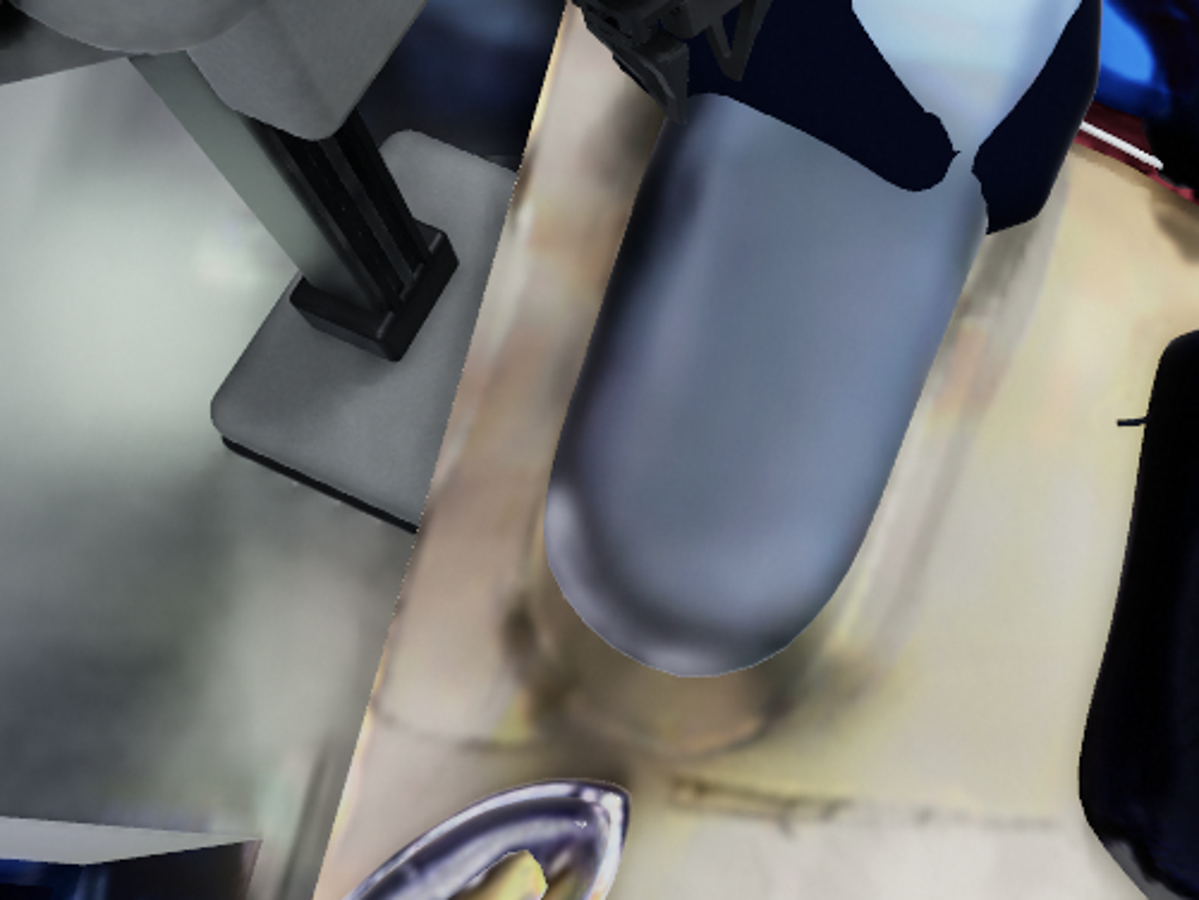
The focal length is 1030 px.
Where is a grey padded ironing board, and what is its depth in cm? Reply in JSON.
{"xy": [728, 530], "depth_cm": 58.3}
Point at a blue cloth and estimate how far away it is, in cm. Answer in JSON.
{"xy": [1164, 27], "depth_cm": 80.8}
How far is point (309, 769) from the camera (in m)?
1.28
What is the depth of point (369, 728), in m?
0.64
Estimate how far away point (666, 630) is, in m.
0.57
